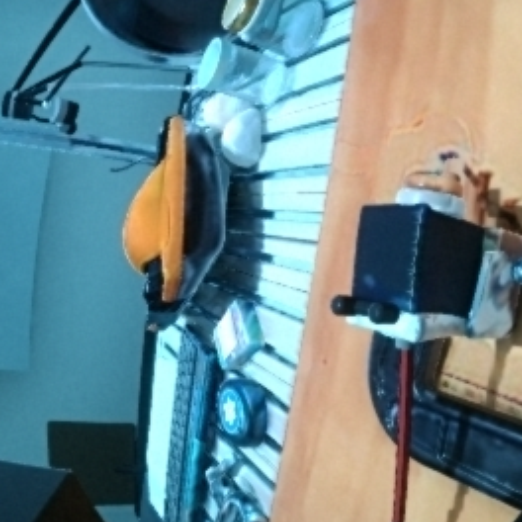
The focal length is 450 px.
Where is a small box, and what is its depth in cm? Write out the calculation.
Position in the image: (240, 339)
Opposite edges: (229, 308), (246, 361)
Apparent size = √((246 − 229)² + (361 − 308)²) = 56 px
Physical size ≈ 6.0 cm
Distance from the camera = focal length × physical size / apparent size = 450 × 6.0 / 56 = 48.2 cm
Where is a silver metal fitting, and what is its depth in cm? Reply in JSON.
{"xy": [224, 491], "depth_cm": 47.3}
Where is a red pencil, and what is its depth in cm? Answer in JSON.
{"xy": [408, 372], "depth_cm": 20.4}
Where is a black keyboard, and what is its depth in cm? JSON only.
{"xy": [184, 489], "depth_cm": 55.4}
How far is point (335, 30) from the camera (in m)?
0.406
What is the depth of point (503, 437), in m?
0.209
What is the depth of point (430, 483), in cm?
26.4
